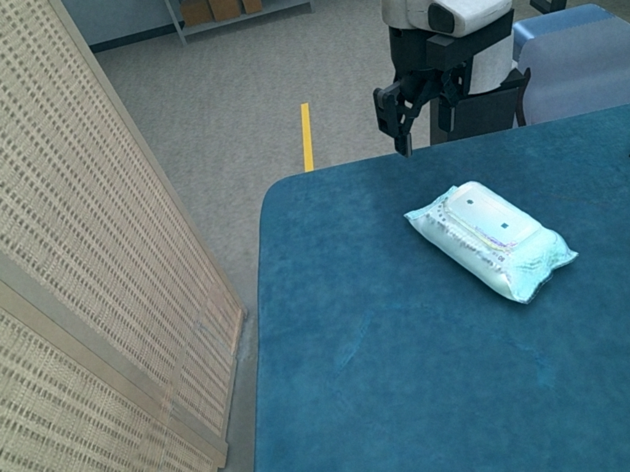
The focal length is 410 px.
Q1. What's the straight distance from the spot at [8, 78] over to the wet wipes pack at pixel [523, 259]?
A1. 31.4 inches

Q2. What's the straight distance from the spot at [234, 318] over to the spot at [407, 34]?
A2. 46.8 inches

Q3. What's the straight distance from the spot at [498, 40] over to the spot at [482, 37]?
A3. 1.0 inches

